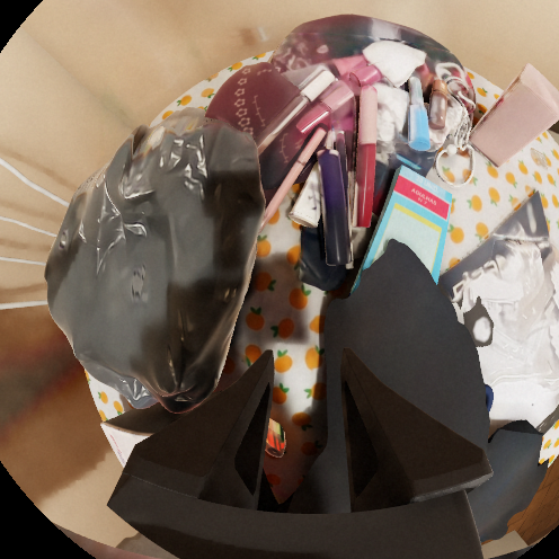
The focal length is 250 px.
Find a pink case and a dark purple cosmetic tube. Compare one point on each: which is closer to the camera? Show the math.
Pink case: pixel (542, 108), depth ≈ 12.6 cm
Dark purple cosmetic tube: pixel (334, 227), depth ≈ 19.9 cm
Comparison: 12.6 < 19.9
Answer: pink case
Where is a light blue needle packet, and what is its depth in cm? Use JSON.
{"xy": [417, 205], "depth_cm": 20.6}
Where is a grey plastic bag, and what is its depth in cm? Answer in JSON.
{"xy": [125, 298], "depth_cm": 16.8}
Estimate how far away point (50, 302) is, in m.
0.15
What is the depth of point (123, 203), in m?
0.17
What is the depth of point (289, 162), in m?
0.22
